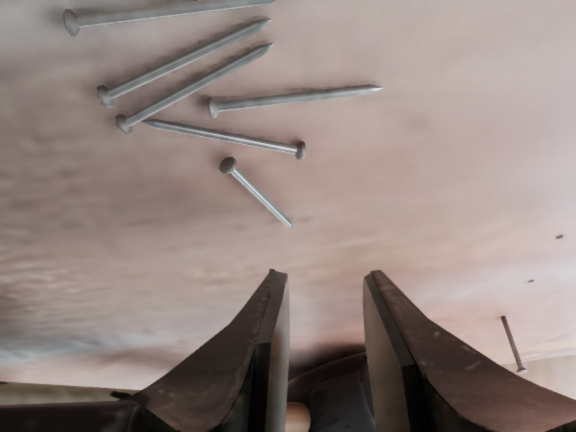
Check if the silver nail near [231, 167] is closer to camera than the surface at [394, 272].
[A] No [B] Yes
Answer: B
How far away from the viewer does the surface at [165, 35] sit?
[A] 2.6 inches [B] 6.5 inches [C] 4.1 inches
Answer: C
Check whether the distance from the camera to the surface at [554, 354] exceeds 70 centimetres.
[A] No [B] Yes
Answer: A
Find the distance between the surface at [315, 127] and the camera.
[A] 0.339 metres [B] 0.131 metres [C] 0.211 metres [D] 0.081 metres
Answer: B
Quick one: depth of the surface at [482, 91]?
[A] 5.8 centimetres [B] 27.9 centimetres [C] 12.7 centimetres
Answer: C
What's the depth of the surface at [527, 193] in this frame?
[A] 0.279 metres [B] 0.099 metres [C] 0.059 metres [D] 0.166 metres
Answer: D
